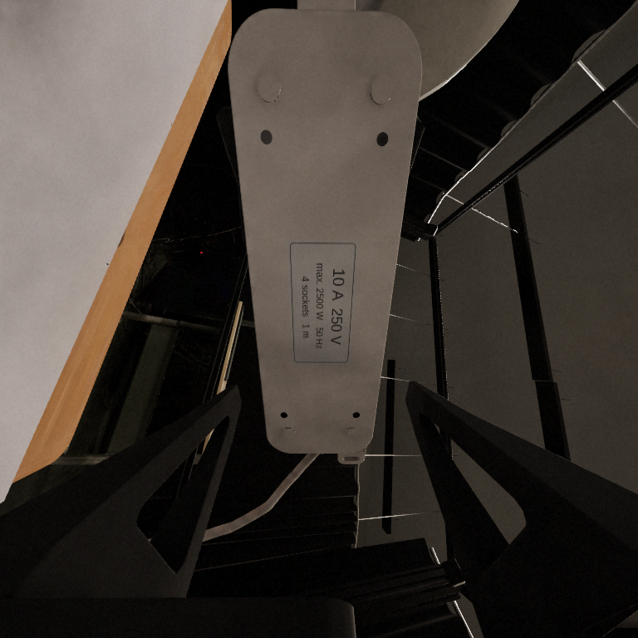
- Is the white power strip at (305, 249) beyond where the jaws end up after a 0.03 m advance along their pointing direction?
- no
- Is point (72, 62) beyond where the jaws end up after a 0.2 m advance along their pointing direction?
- no
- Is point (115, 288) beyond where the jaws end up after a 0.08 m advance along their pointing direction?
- yes
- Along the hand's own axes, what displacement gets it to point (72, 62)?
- left by 0.163 m, then up by 0.175 m, then forward by 0.112 m
